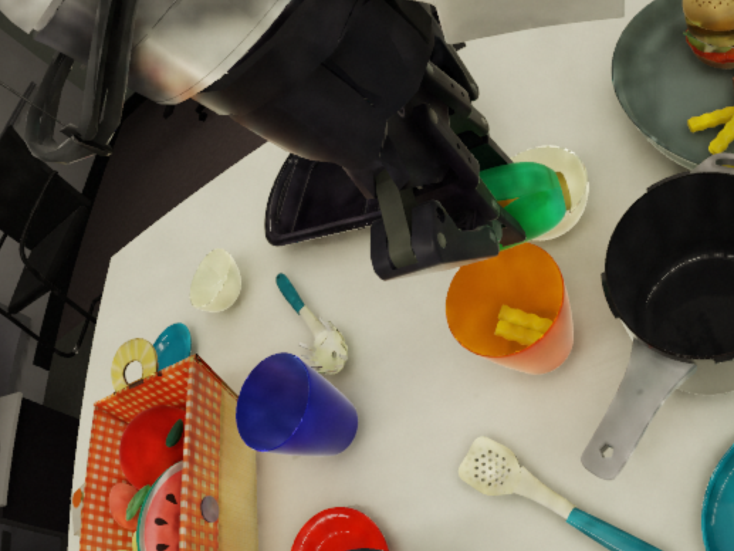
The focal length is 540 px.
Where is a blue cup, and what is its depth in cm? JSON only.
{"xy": [277, 385], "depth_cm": 43.5}
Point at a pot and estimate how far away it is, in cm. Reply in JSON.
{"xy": [676, 283], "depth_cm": 34.0}
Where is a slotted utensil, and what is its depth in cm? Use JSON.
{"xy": [538, 493], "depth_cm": 32.8}
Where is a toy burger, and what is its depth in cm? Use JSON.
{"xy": [726, 31], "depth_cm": 34.3}
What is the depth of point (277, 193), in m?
0.60
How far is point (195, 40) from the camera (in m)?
0.11
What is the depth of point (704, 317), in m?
0.32
